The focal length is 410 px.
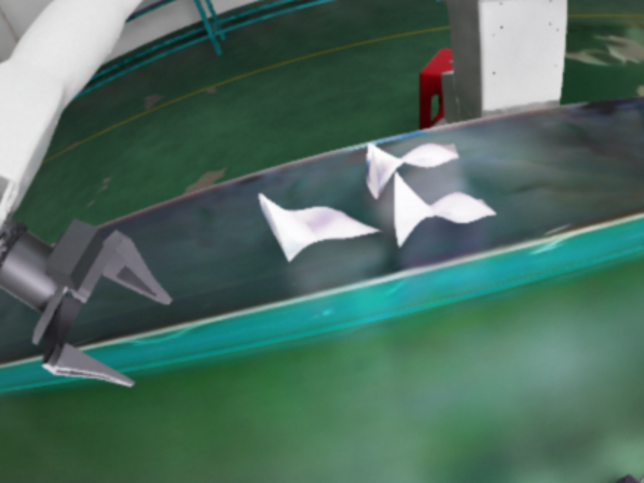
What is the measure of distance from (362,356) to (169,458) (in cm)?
26.4

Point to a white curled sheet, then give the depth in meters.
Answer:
(426, 154), 0.561 meters

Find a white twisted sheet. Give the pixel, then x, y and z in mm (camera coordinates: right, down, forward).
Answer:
(408, 200), at (100, -49, 471)

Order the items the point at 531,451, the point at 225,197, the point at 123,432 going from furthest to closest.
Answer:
the point at 225,197 → the point at 123,432 → the point at 531,451

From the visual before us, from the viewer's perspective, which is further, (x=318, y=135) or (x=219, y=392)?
(x=318, y=135)

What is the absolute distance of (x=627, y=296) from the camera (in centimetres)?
41.5

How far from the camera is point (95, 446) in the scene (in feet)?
1.459

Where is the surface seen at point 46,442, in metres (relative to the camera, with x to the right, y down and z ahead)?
(-0.409, 0.288, 0.461)

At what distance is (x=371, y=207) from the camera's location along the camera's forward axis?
60.1 centimetres

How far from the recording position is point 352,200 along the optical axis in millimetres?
621

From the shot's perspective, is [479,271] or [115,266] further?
[479,271]

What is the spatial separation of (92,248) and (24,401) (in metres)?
0.489

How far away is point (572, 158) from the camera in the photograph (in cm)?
57.8

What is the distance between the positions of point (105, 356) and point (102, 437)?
124 mm

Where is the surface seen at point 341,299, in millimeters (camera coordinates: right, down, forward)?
(25, 71, 504)

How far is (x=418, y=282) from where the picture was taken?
0.493m

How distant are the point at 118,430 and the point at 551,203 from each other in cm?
67.5

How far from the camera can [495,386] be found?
0.394m

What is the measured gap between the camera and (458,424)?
37.8 centimetres
